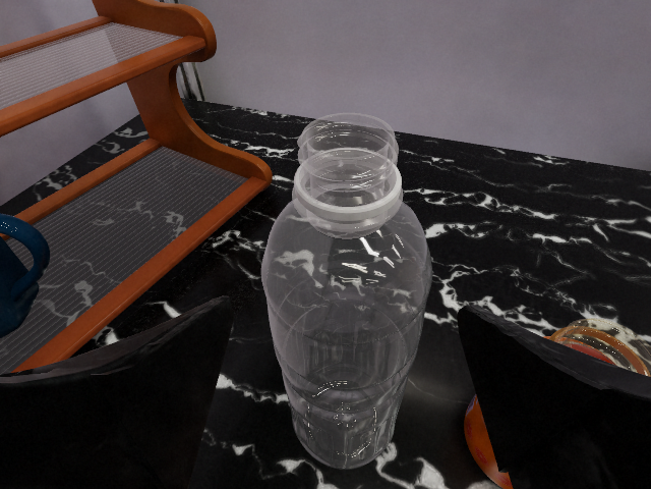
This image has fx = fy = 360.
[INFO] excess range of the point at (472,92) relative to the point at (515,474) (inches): 15.0
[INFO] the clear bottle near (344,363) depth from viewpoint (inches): 4.8
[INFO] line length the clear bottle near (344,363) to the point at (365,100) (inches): 19.8
